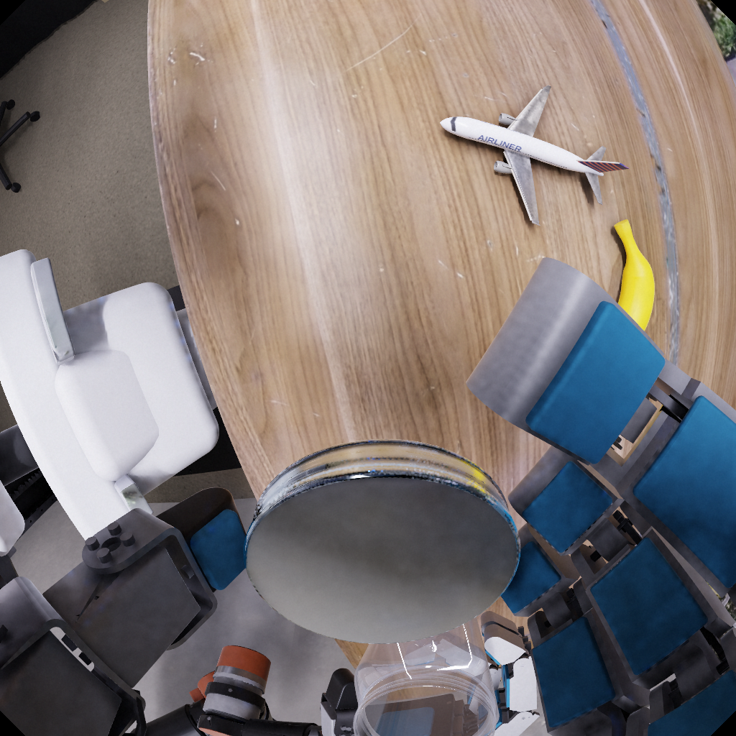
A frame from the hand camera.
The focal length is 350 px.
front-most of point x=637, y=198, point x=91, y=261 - Point x=637, y=198
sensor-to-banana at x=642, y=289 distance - 230 mm
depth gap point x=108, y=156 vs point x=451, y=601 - 823 mm
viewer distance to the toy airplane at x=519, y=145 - 204 mm
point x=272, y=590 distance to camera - 92 mm
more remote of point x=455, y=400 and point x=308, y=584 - Point x=455, y=400
